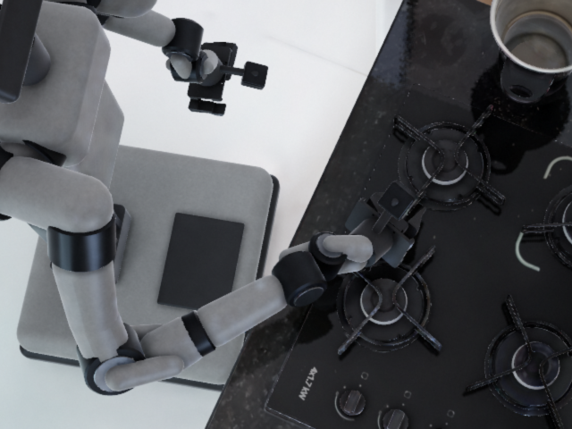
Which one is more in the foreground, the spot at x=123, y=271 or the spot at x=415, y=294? the spot at x=415, y=294
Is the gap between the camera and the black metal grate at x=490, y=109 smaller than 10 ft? yes
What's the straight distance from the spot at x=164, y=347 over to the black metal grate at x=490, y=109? ~2.1 ft
